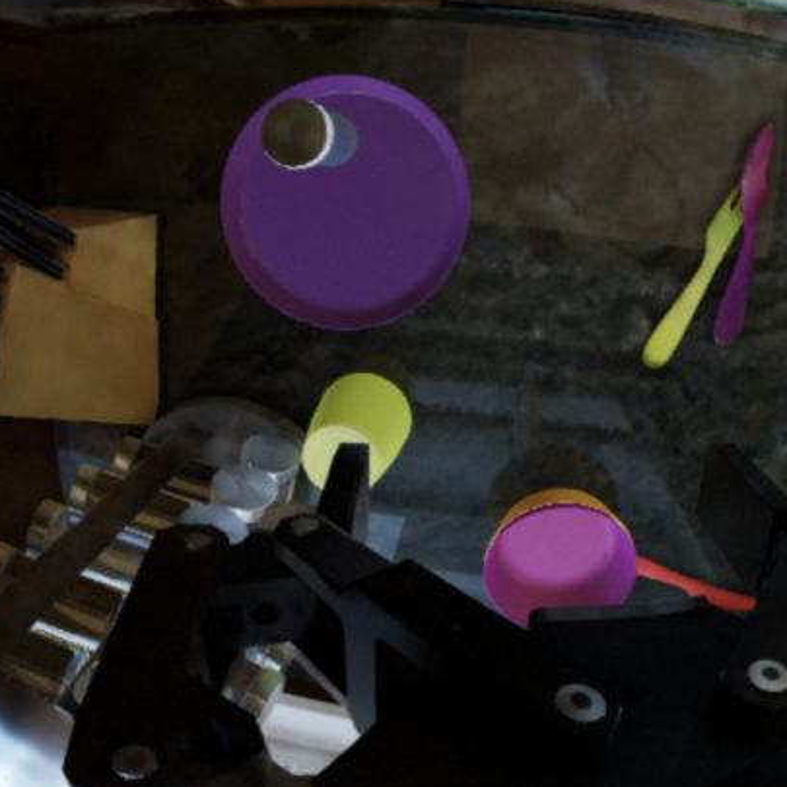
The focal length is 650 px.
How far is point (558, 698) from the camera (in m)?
0.063
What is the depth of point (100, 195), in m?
0.501
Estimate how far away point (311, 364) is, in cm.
50.9
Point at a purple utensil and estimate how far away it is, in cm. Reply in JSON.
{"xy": [754, 201], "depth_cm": 42.7}
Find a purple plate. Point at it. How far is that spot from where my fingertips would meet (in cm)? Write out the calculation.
Where the fingertips would meet: pixel (534, 459), depth ≈ 16.6 cm
Purple plate: pixel (348, 249), depth ≈ 48.1 cm
Ahead = object depth − fingertip depth = 48.1 − 16.6 = 31.5 cm
Right of the fingertips ≈ -8.2 cm
Down from the fingertips ≈ -8.8 cm
Straight-line distance = √(ahead² + right² + down²) = √(31.5² + (-8.2)² + (-8.8)²) = 33.7 cm
